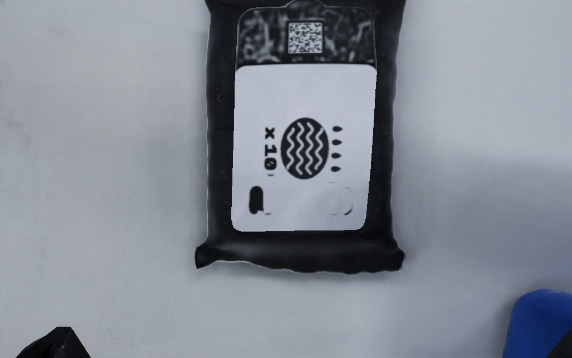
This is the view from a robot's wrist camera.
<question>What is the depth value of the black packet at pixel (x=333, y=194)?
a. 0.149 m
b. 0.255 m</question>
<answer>a</answer>
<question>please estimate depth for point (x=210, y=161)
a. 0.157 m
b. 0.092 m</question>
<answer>a</answer>
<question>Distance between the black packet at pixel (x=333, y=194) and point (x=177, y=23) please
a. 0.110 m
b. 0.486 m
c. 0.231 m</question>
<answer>a</answer>
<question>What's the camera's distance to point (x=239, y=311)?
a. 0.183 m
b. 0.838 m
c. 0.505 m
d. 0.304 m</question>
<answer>a</answer>
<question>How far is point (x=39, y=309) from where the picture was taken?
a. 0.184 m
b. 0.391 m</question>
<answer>a</answer>
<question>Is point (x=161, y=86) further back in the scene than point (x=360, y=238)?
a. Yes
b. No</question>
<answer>a</answer>
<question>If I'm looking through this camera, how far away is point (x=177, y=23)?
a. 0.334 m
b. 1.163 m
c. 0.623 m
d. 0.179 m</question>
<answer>d</answer>
